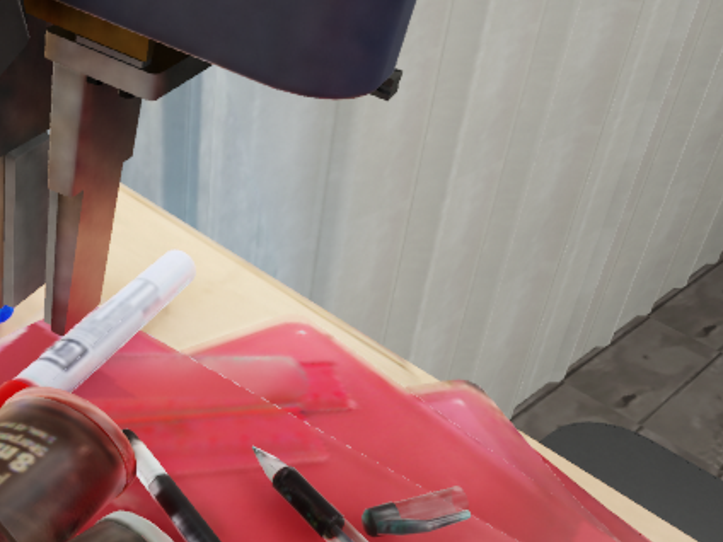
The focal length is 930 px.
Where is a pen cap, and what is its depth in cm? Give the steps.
Location: (425, 507)
Opposite edges: (363, 527), (468, 503)
Span in the image = sqrt((468 - 363)**2 + (527 - 503)**2) = 108 px
Actual span ~ 3.2 cm
Depth = focal length * actual span / span in the image = 930 * 3.2 / 108 = 27.6 cm
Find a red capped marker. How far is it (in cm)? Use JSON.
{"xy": [150, 294], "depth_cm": 32.6}
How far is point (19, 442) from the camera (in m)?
0.23
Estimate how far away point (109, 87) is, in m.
0.22
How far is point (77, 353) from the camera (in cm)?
29.1
